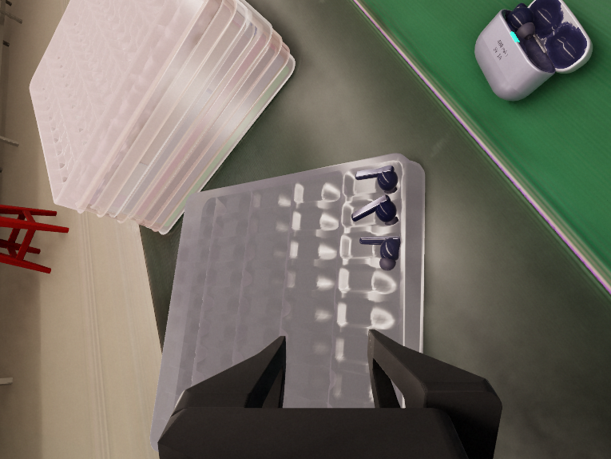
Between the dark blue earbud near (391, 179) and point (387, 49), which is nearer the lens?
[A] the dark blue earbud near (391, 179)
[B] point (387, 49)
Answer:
[A] the dark blue earbud near (391, 179)
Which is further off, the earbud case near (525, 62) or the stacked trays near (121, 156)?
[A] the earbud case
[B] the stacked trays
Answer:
[B] the stacked trays
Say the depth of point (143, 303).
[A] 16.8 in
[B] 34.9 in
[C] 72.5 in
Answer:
[C] 72.5 in
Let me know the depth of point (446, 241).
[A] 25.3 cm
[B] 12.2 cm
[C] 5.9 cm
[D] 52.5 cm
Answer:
[A] 25.3 cm
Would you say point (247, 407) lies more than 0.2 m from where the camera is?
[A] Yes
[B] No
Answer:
[B] No
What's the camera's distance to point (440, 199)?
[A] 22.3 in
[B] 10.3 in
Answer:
[B] 10.3 in
